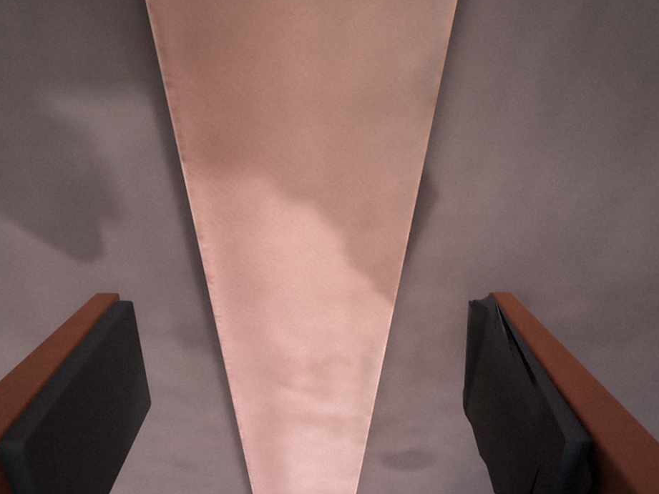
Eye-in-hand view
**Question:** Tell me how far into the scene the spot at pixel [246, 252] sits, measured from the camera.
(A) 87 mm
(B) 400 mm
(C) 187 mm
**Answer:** (A) 87 mm

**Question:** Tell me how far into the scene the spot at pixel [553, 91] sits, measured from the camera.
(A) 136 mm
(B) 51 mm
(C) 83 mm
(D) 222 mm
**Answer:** (C) 83 mm

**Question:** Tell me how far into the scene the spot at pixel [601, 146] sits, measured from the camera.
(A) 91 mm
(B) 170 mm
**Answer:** (A) 91 mm

